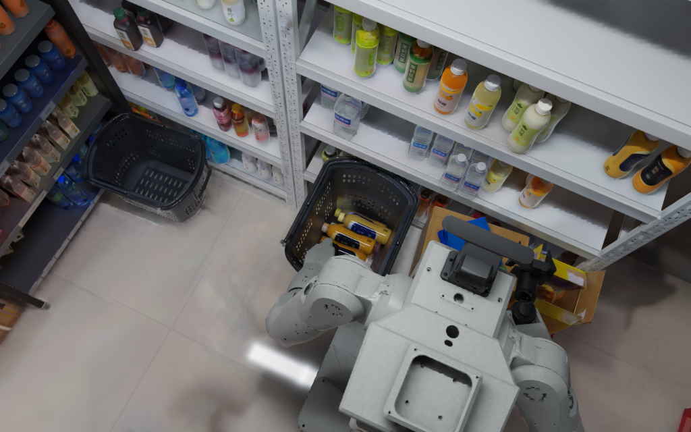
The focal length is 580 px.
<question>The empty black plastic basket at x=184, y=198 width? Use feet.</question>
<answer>1.8</answer>
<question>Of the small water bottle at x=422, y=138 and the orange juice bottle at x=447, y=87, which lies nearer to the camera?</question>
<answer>orange juice bottle</answer>
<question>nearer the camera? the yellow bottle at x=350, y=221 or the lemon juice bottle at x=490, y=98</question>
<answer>lemon juice bottle</answer>
